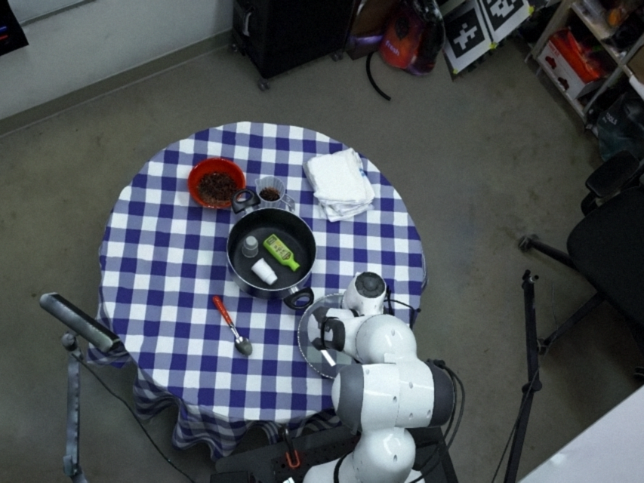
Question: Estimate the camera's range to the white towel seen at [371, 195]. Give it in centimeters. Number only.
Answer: 225

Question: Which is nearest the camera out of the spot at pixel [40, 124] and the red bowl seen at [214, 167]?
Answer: red bowl seen at [214, 167]

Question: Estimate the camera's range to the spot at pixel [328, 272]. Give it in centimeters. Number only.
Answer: 217

